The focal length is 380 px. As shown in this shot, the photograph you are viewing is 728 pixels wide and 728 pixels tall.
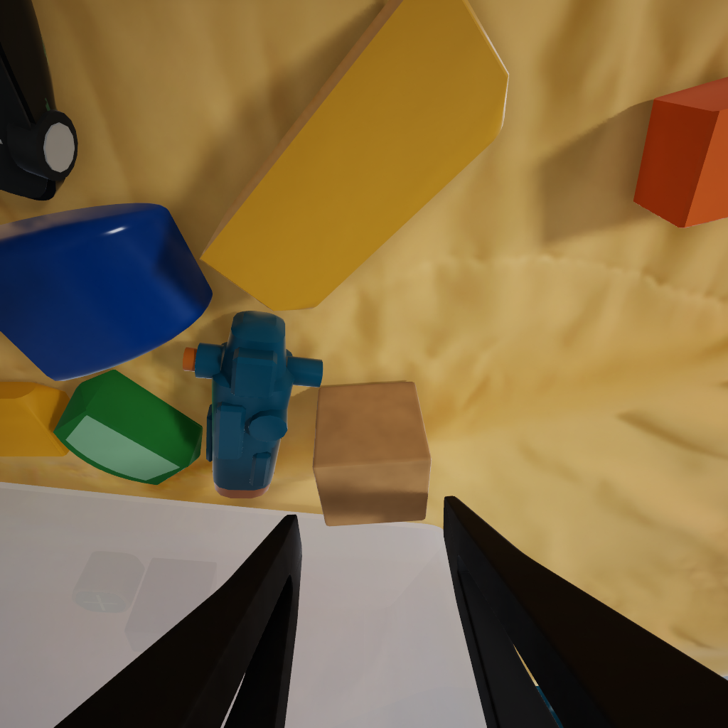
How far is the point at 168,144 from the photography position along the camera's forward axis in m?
0.077

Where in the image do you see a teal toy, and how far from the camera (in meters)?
(250, 350), 0.090 meters

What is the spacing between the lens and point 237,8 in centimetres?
6.5

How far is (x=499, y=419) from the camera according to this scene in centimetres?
13.1

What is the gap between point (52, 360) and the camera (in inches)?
3.21

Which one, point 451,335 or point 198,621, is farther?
point 451,335

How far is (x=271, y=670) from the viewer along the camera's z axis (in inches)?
3.23

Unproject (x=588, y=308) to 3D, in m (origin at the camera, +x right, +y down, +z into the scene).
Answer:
(0.061, -0.015, 0.103)

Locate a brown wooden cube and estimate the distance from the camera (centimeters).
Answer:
(389, 446), 9.7 centimeters

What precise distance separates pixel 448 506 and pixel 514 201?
0.246 feet

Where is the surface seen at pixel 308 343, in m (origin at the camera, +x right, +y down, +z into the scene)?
(-0.016, -0.006, 0.108)

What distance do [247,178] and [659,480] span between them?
0.191 m

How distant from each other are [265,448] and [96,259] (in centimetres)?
6.1

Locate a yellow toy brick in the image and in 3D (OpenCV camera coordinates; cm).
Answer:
(399, 102), at (0.5, -3.5, 5.1)

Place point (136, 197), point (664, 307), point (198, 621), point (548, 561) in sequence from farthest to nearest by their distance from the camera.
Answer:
point (548, 561) > point (664, 307) > point (136, 197) > point (198, 621)

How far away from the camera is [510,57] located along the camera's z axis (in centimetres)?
7.0

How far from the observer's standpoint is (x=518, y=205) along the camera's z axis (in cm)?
8.5

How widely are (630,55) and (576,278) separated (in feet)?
0.146

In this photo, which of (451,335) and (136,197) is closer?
(136,197)

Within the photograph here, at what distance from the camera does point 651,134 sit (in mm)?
74
